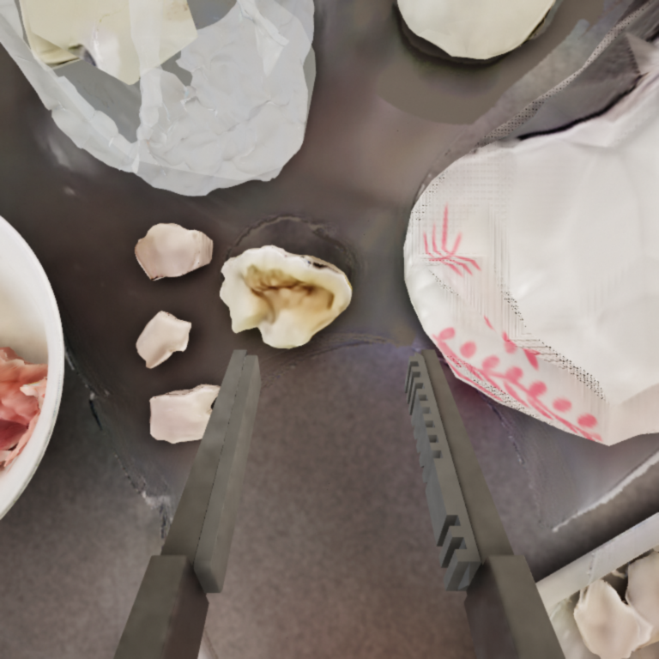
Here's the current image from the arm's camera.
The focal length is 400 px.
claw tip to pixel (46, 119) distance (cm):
26
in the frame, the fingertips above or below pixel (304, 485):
above
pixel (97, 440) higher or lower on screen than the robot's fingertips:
lower
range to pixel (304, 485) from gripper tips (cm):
12
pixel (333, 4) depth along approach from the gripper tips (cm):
22
